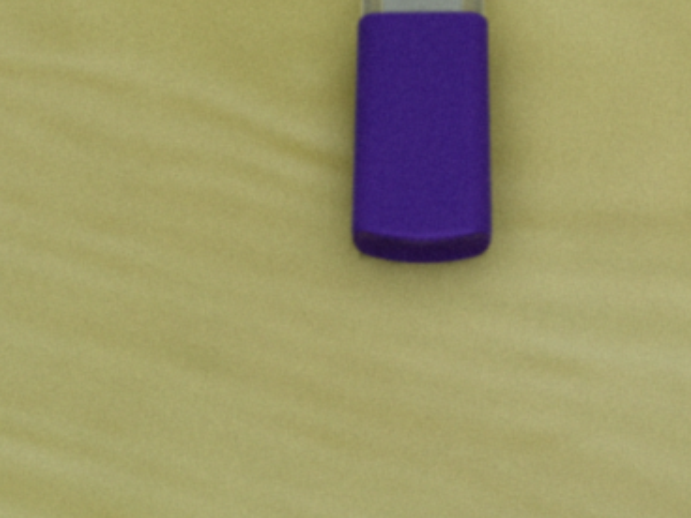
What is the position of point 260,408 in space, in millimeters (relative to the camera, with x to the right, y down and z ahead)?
(-12, 20, 217)

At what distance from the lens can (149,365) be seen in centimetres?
22.1

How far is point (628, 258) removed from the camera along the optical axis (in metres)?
0.23

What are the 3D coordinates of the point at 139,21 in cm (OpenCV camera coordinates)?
(-3.3, -3.8, 24.7)

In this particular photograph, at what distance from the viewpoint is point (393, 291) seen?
0.737ft

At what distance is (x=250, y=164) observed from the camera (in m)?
0.23

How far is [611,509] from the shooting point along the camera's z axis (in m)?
0.21

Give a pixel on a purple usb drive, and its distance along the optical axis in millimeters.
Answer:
[444, 59], 232 millimeters

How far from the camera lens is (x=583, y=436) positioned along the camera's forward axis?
0.702 ft

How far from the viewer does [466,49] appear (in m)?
0.23

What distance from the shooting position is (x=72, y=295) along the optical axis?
0.742ft

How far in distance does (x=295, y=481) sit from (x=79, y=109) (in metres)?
0.07
